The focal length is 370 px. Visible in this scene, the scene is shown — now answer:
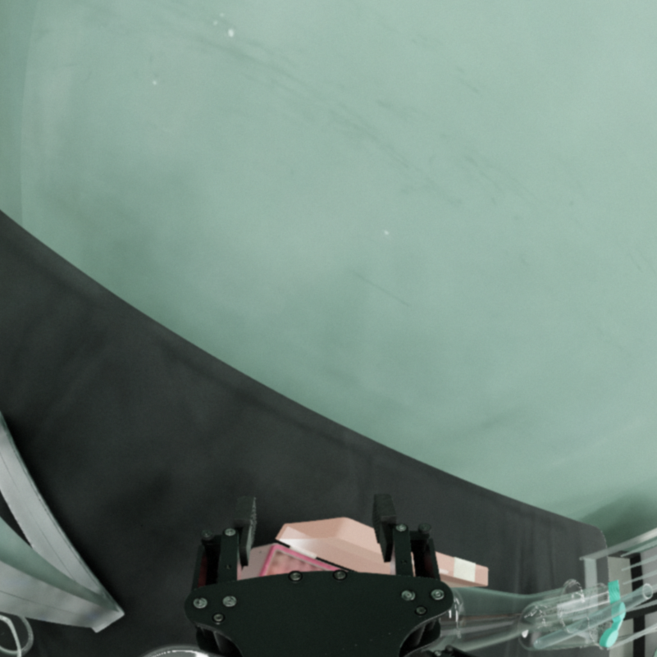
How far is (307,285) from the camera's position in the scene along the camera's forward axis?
597 millimetres

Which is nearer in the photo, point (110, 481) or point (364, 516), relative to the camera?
point (110, 481)

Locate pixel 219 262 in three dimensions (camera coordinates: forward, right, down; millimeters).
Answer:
(599, -184, -111)

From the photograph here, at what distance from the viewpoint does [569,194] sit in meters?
0.395

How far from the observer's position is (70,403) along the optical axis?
0.227m

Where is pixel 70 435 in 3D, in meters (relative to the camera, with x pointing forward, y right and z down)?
(0.215, -0.184, 0.082)

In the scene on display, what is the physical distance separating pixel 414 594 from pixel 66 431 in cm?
24.5

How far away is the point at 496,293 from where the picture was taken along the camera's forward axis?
53.0 centimetres

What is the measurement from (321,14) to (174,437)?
0.452 metres

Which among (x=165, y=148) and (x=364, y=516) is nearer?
(x=364, y=516)

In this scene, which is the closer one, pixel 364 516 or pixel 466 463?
pixel 364 516

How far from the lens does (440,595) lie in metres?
0.100

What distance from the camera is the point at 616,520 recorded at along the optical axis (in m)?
1.186

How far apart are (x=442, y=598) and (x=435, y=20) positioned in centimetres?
46.9

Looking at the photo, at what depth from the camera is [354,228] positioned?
505mm

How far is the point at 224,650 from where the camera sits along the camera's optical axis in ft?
0.299

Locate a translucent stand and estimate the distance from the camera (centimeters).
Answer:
(591, 576), 38.3 centimeters

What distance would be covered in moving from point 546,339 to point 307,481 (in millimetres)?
493
